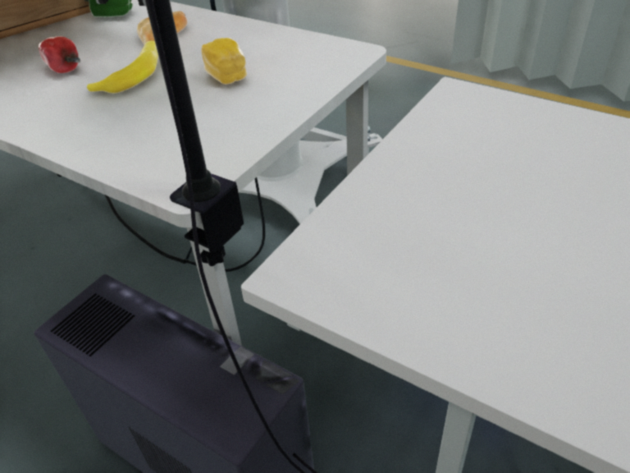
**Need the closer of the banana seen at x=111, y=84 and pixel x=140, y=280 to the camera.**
banana seen at x=111, y=84

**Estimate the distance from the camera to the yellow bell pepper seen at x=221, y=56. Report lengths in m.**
1.03

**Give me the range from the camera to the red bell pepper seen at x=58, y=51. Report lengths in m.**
1.10

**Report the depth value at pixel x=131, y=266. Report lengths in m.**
1.80

